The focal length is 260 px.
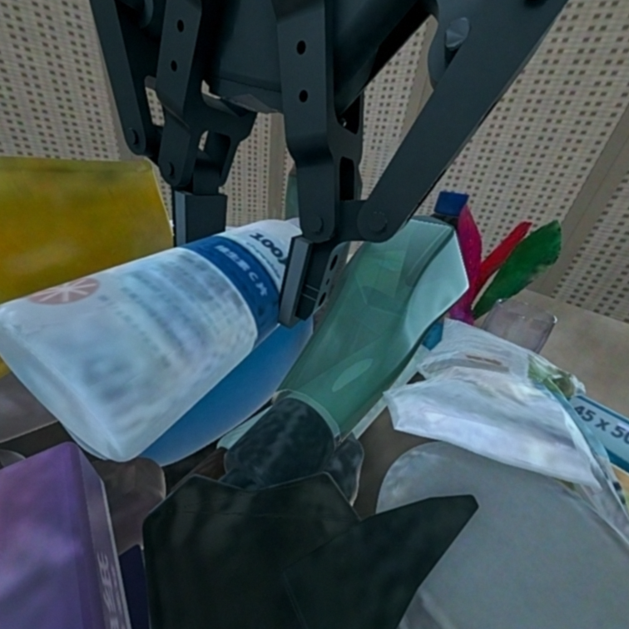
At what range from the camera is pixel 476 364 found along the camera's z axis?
151mm

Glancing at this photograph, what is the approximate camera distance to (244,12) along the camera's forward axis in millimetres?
67

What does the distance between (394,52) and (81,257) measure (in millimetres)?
125

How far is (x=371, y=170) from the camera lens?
872 mm

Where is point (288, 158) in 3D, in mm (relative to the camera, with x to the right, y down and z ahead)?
(-104, -615, 1008)

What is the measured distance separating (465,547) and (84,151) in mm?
1211

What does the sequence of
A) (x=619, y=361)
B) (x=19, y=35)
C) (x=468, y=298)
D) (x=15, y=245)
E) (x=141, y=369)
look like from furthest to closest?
(x=19, y=35)
(x=619, y=361)
(x=468, y=298)
(x=15, y=245)
(x=141, y=369)

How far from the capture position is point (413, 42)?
0.705 m

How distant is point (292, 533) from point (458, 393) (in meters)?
0.081

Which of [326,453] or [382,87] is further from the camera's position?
[382,87]

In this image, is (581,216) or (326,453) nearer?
(326,453)

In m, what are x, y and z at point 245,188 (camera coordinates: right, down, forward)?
(-0.282, -0.511, 1.037)

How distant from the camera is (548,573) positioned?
64 mm

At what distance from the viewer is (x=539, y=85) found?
645 mm

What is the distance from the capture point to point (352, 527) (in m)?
0.063

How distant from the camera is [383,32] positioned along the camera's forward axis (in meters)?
0.060

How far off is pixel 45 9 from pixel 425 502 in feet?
4.110
